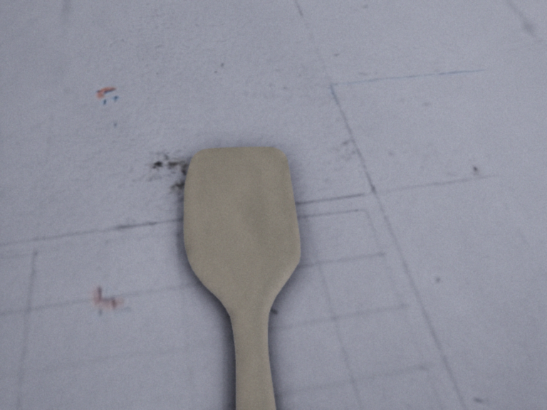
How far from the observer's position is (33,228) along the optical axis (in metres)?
0.143

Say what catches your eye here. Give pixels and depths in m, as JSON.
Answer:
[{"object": "green handled cream spatula", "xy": [240, 248], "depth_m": 0.137}]

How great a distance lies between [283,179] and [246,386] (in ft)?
0.245

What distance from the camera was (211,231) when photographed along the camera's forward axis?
0.460 ft

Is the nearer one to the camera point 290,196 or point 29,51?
point 290,196

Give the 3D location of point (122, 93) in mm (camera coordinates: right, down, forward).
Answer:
(-67, -50, 182)

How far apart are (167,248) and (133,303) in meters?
0.022

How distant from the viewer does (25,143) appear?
0.536 ft

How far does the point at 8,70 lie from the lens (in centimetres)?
18.5

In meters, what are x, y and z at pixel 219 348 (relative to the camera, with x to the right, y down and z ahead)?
(-0.017, 0.044, 0.126)

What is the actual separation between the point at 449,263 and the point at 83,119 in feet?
0.512

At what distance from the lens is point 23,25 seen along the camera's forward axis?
20.3 cm

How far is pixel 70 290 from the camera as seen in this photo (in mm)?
132

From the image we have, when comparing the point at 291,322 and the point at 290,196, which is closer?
the point at 291,322

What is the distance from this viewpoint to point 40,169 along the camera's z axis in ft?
0.515

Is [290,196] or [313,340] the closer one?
[313,340]

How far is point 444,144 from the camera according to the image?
179mm

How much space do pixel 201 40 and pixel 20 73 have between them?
8.4cm
